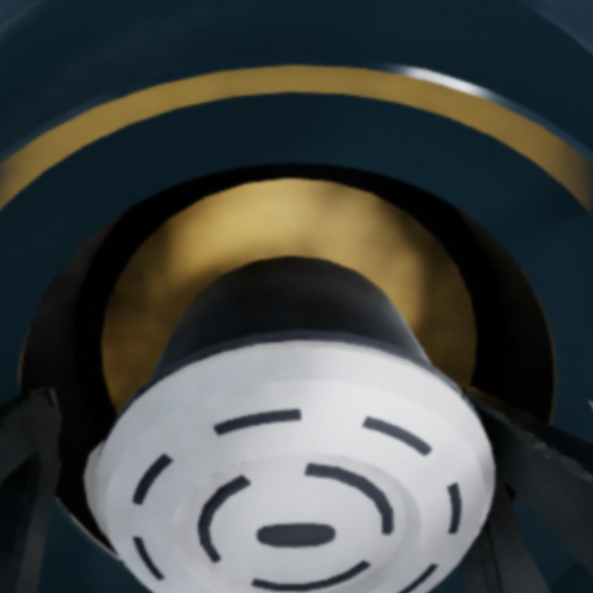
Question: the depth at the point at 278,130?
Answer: roughly 71 mm

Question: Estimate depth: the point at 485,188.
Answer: roughly 75 mm

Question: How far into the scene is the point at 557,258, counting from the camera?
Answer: roughly 80 mm

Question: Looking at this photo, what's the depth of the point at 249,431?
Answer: roughly 64 mm

